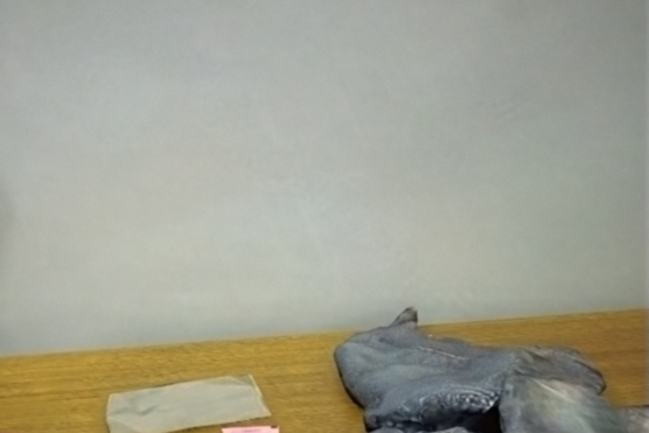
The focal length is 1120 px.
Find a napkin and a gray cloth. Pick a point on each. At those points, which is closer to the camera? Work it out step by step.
Napkin: pixel (220, 391), depth ≈ 117.9 cm
Gray cloth: pixel (489, 420), depth ≈ 102.2 cm
Comparison: 102.2 < 117.9
Closer: gray cloth
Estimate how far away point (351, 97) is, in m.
1.219
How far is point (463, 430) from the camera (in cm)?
93.8
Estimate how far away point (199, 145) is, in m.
1.235
